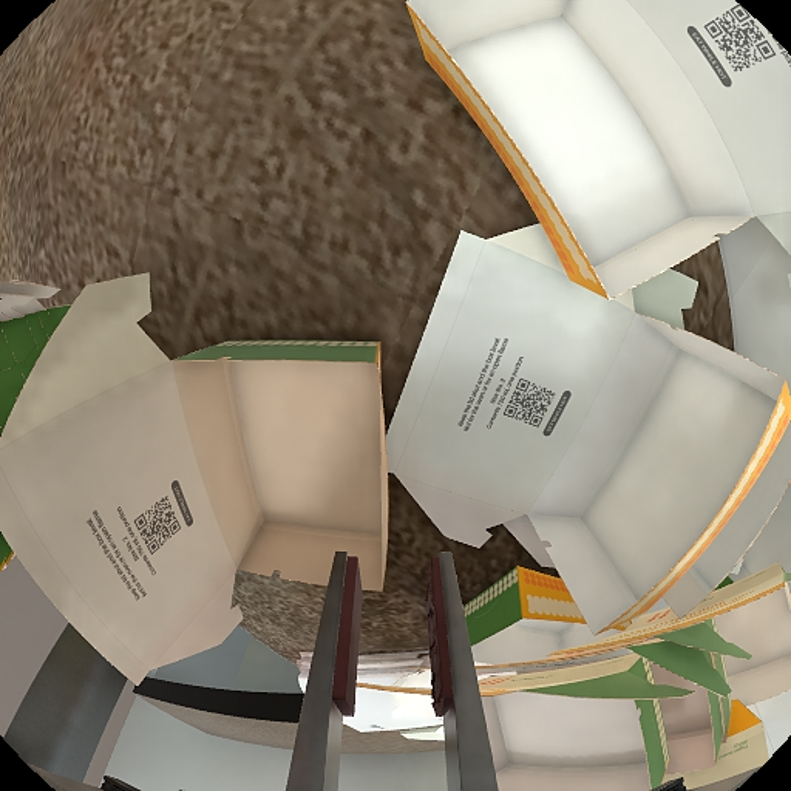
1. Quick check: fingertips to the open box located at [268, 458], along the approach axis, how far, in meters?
0.141 m
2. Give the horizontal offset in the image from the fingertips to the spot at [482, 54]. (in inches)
right: 2.0 in
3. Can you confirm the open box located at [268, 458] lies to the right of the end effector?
nope
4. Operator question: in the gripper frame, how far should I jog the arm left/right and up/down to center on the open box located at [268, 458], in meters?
left: 0.094 m / down: 0.063 m
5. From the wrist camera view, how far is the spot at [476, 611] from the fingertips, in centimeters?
25.6 cm
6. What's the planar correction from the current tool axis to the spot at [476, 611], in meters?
right: 0.077 m / down: 0.221 m
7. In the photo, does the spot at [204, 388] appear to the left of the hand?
yep
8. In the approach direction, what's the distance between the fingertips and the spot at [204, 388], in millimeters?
116 mm
